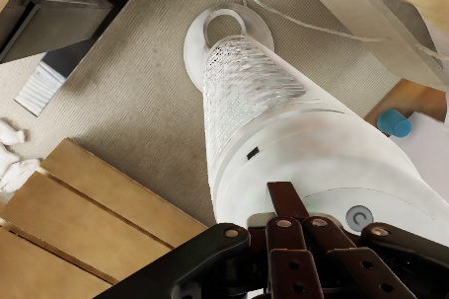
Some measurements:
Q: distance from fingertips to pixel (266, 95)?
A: approximately 12.0 cm
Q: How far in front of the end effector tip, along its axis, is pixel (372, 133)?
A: approximately 4.2 cm
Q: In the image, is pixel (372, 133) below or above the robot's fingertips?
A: above
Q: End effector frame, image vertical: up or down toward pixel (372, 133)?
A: up
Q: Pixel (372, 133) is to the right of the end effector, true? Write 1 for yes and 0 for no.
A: 1
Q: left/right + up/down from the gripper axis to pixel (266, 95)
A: 1.1 cm right, then 2.8 cm up
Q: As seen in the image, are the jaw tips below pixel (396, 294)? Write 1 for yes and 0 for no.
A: 0
